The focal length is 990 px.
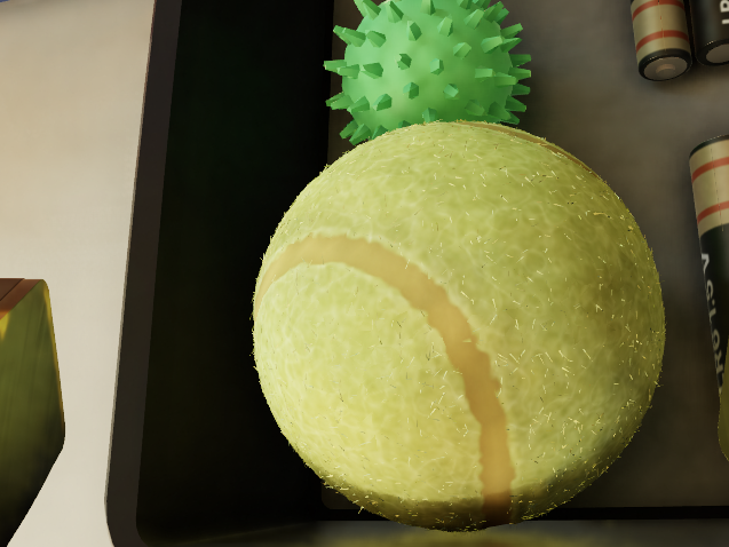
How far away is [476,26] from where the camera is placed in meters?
0.177

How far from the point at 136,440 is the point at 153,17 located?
0.076m

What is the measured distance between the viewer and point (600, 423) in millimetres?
135

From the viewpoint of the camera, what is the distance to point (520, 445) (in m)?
0.131

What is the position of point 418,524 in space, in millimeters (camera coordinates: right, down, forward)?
(8, 37, 146)

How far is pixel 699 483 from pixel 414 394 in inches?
2.76

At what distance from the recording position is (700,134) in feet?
0.631

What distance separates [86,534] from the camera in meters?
0.202

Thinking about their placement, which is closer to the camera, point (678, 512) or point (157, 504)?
point (157, 504)

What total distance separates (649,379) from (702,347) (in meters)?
0.043

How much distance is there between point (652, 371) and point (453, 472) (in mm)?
34

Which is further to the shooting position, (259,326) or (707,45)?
(707,45)

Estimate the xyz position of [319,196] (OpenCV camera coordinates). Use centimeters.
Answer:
(-0.6, -1.1, 14.4)

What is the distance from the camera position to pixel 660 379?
0.179 m

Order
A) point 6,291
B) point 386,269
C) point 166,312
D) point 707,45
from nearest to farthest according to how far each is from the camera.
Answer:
point 6,291, point 386,269, point 166,312, point 707,45

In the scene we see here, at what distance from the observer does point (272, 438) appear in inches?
7.09

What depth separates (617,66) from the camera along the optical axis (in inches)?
7.94
